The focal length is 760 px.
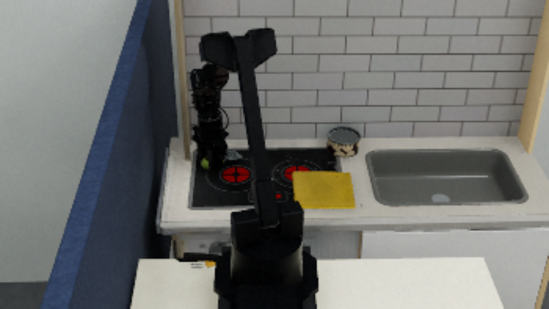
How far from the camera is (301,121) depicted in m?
1.520

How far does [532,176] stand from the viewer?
4.706 feet

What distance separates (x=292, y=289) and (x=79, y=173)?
1152mm

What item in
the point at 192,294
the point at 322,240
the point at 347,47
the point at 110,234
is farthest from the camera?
the point at 347,47

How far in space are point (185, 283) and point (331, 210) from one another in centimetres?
30.2

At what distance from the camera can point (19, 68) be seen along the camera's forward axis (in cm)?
188.4

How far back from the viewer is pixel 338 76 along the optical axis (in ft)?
4.810

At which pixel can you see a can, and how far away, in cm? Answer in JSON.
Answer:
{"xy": [349, 146], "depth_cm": 147.0}

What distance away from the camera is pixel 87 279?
887 mm

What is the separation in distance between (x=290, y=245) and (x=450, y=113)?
594mm

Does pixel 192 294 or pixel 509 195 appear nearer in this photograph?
pixel 192 294

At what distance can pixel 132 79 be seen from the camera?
4.068 feet

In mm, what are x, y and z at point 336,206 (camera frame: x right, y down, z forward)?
(111, 92, 1344)

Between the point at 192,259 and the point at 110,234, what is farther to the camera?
the point at 192,259

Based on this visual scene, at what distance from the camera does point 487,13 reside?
4.602 ft

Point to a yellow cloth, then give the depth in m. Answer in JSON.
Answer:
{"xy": [333, 189], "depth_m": 1.384}

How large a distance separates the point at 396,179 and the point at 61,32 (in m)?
0.887

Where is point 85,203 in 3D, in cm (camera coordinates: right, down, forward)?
(-23.3, 6.0, 94.5)

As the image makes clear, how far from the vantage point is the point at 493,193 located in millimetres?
1483
